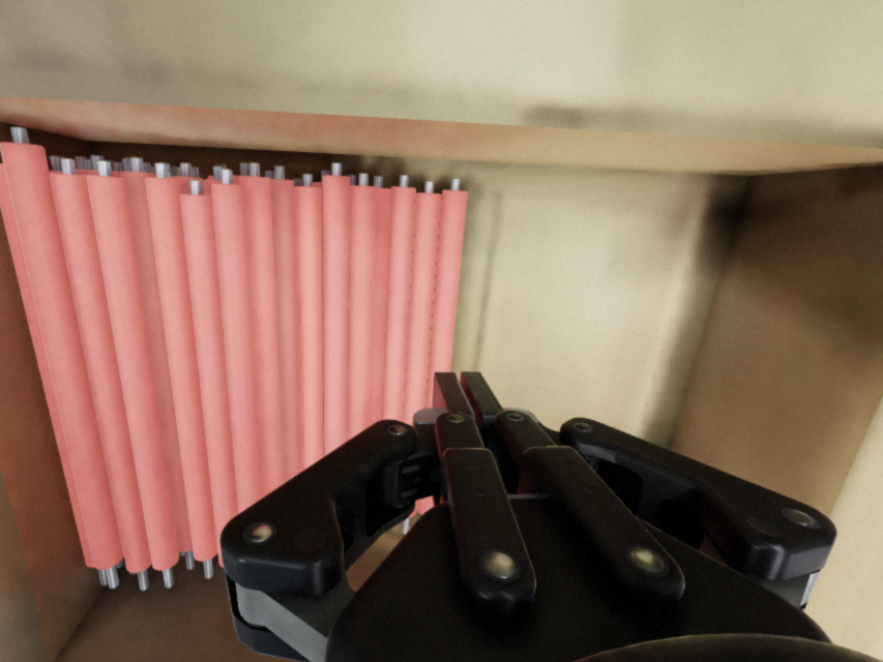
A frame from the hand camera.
### What's the remaining forward stroke to the red roller seen at <130, 301>? Reply in plain English.
Approx. 5.2 cm.

### What's the remaining forward stroke to the red tube seen at <421, 341>? Reply in plain English.
Approx. 9.3 cm.

### What's the remaining forward stroke to point <110, 571>? Reply in plain English.
Approx. 4.6 cm.

### What's the remaining forward stroke to point <179, 100>? Reply in plain English.
Approx. 1.1 cm.

### What's the remaining forward stroke to point <665, 223>? Reply in plain English.
Approx. 9.4 cm.

### From the wrist cam's point of view, where is the red roller seen at <130, 301> relative to the gripper's aim, horizontally and vertically? Reply in plain English.
That's 15.0 cm to the left and 2.9 cm up.

### To center point <179, 100> on the gripper's axis, what sideways and vertical motion is required? Reply in plain English.
9.7 cm to the left and 10.7 cm up to line up with point <179, 100>.

